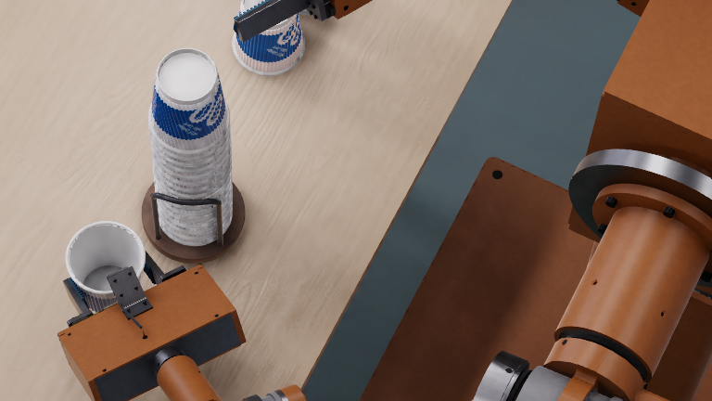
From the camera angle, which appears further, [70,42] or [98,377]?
[70,42]

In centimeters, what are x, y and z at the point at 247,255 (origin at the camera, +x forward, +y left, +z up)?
(265.3, 11.4, -5.8)

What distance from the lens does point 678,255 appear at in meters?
1.948

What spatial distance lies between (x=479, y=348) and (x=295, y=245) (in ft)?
1.337

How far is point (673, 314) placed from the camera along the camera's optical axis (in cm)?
194.4

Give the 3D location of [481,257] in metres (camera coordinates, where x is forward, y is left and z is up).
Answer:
(3.034, -0.150, -0.068)

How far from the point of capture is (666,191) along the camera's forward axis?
1945 mm

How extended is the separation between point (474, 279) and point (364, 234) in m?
0.382

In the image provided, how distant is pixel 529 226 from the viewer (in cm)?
305.4

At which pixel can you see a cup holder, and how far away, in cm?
(235, 231), 265.1 cm

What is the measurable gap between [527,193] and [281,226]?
0.496 m

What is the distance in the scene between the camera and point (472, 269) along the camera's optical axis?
3027 mm

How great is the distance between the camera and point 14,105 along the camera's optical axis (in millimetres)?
2716

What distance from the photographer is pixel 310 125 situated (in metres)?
2.719

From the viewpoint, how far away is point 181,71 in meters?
2.385

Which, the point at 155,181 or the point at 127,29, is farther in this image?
the point at 127,29

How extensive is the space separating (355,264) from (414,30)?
28.6 cm

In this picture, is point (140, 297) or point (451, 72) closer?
point (140, 297)
